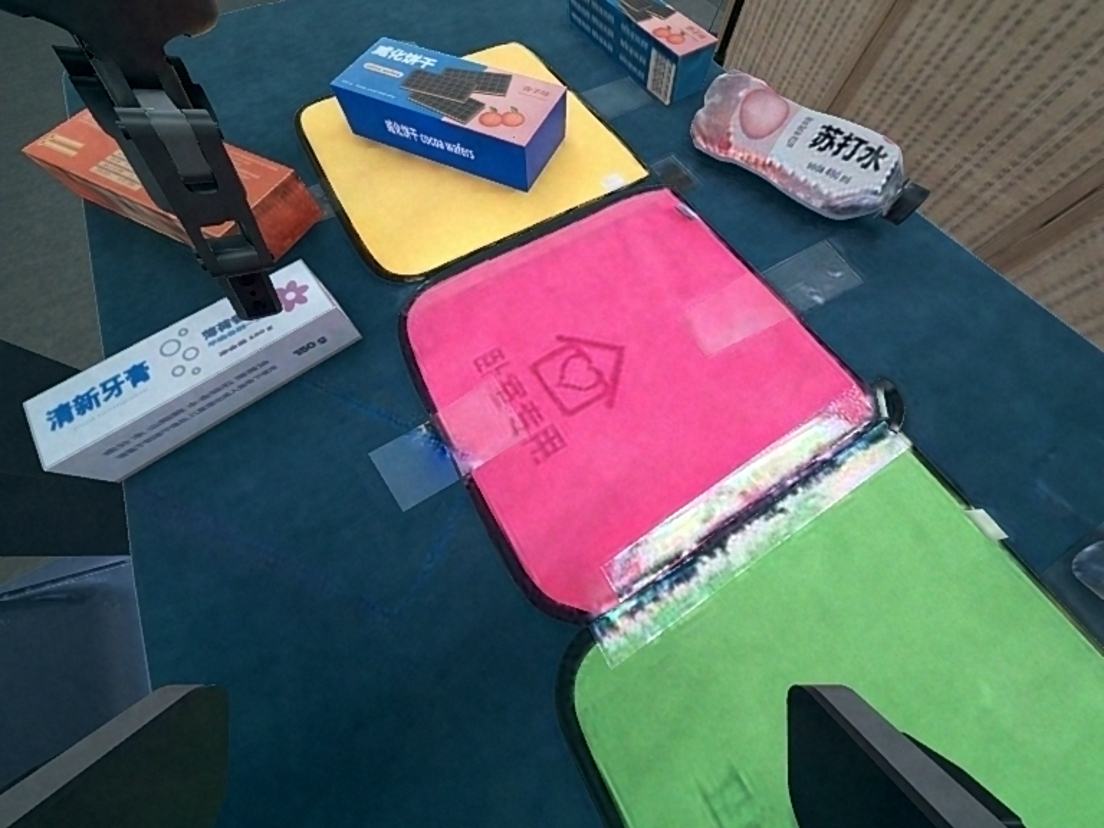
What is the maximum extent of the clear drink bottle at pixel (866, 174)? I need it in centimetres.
18.6 cm
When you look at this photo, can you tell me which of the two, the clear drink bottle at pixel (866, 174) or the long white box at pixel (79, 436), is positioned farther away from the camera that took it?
the clear drink bottle
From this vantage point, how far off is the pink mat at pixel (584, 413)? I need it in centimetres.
26.6 cm
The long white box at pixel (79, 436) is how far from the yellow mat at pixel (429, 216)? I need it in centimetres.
29.4 cm
